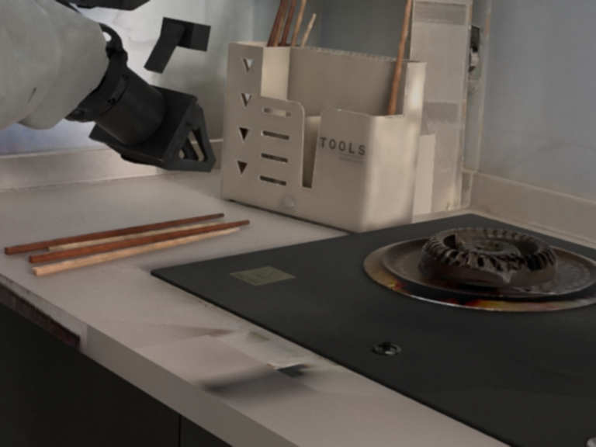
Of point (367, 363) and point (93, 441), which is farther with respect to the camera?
point (93, 441)

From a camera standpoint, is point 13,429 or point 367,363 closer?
point 367,363

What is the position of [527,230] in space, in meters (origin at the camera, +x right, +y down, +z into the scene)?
(0.235, 0.008, 1.238)

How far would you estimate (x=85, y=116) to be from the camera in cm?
102.9

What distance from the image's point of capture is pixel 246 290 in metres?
1.018

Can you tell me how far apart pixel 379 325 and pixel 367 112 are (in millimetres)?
375

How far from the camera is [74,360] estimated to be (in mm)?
1017

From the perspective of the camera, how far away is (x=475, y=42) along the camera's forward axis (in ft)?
4.545

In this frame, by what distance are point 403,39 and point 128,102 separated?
0.316 metres

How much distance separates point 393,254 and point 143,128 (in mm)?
257

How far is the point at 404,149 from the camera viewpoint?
124.3 centimetres

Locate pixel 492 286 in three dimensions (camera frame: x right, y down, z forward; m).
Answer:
(0.166, 0.054, 1.029)

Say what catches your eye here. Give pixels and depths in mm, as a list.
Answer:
- red brown chopstick [233, 224]: 1242 mm
- cream utensil holder [323, 106]: 1301 mm
- long light chopstick [79, 262]: 1075 mm
- burner [503, 251]: 1078 mm

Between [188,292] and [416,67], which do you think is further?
[416,67]

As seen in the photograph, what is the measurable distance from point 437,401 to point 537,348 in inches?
5.38

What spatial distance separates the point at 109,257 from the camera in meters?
1.101

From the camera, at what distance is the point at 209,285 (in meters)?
1.027

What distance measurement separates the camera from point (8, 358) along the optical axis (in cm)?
112.3
